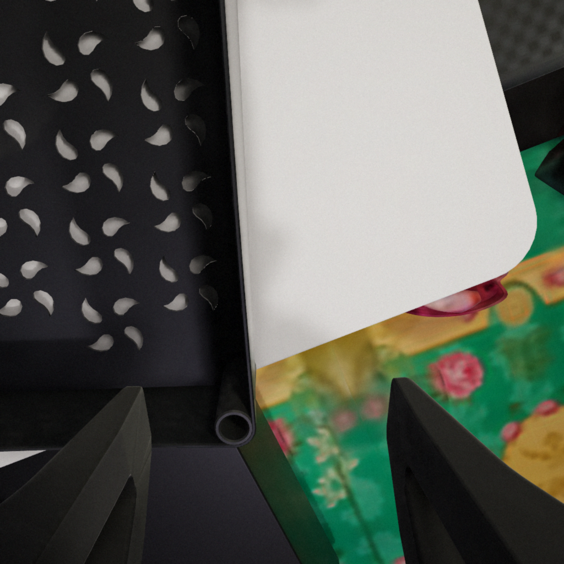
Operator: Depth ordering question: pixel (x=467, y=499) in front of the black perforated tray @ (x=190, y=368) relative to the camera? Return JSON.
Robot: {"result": true}
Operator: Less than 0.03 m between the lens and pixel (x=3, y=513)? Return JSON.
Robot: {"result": false}
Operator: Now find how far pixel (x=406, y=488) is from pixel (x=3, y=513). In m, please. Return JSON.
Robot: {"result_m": 0.059}
